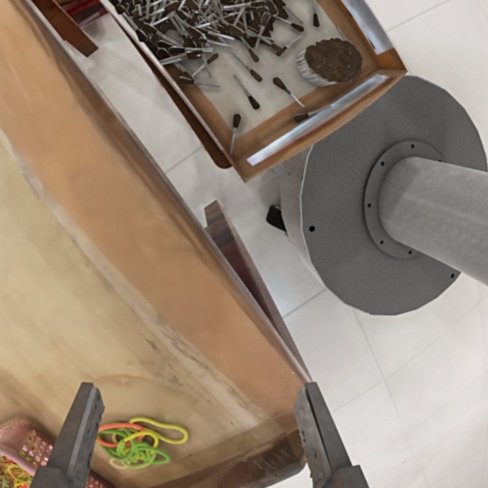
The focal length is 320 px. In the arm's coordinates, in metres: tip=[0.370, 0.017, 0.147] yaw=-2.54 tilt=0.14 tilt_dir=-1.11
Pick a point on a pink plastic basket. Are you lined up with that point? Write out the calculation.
Pink plastic basket: pixel (11, 443)
Where the gripper would land: (196, 309)
Offset right in the picture ≈ -0.140 m
Offset up in the picture ≈ -0.107 m
Picture right, in the arm's axes = (cos(yaw), sin(yaw)) = (cos(-2.54), sin(-2.54)) = (-0.824, -0.566)
Picture up, in the arm's axes = (-sin(yaw), cos(yaw)) = (0.566, -0.824)
Move = offset right × picture right + offset up × picture up = -0.140 × (-0.824, -0.566) + (-0.107) × (0.566, -0.824) = (0.055, 0.167) m
New position = tip + move = (0.370, 0.017) + (0.055, 0.167) = (0.425, 0.184) m
Distance to move = √(0.055² + 0.167²) = 0.176 m
Lined up (within 0.02 m)? 0.176 ≥ 0.02, so no
